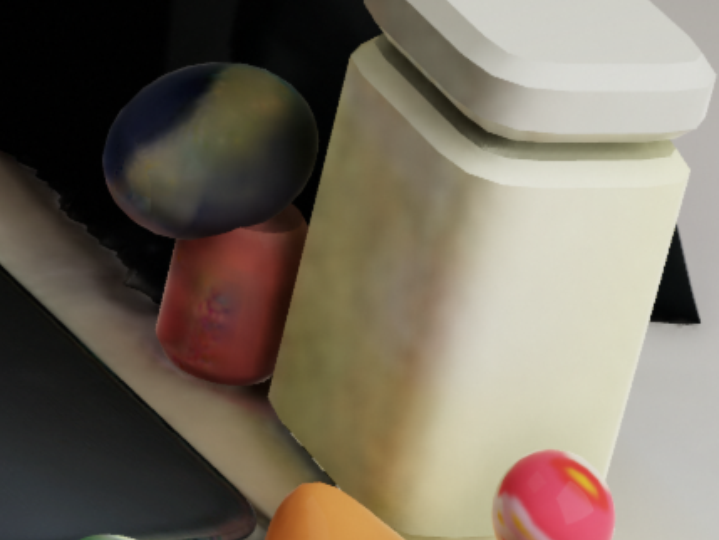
How far does the camera sit from point (x=176, y=349)?
=> around 32.5 inches
From the camera, how far is the jar at (x=512, y=317)?
=> around 30.5 inches
What is the Euclidean distance between point (x=439, y=334) and the jar at (x=512, y=317)?
=> around 0.4 inches
So how far away from us is point (x=14, y=309) in this picture?
=> around 32.4 inches
Estimate depth: point (x=439, y=334).
=> around 30.5 inches
Based on this photo, what's the distance between point (x=496, y=411) and point (x=14, y=309)?
=> around 3.4 inches
Point (x=496, y=411) nearer to the lens than point (x=14, y=17)? Return a boolean.
=> true
